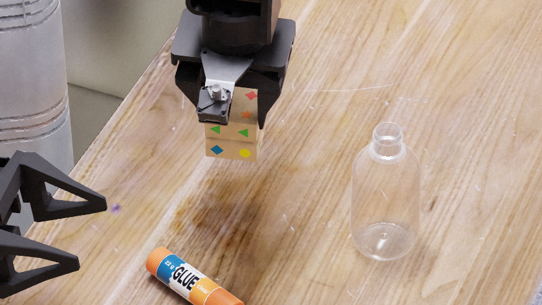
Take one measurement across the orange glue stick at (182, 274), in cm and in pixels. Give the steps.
Real span ≈ 2.7 cm
Opposite edges: (172, 289), (190, 265)
Span in the image = √((190 - 172)² + (289 - 265)²) = 30 px
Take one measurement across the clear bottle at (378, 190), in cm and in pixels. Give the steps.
Real span ≈ 6.3 cm
Opposite edges: (350, 190), (420, 191)
Span in the image = √((420 - 350)² + (191 - 190)²) = 70 px
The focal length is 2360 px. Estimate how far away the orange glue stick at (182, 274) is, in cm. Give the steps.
Distance = focal length × real span / span in the image = 2360 × 2.7 / 30 = 212.4 cm
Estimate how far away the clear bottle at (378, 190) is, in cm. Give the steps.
Distance = focal length × real span / span in the image = 2360 × 6.3 / 70 = 212.4 cm
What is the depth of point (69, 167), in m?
3.316
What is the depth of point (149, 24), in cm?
348.3
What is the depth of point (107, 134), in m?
2.270
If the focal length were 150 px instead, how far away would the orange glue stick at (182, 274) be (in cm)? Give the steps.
Distance = focal length × real span / span in the image = 150 × 2.7 / 30 = 13.5 cm
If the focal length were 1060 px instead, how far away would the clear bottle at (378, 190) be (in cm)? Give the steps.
Distance = focal length × real span / span in the image = 1060 × 6.3 / 70 = 95.4 cm
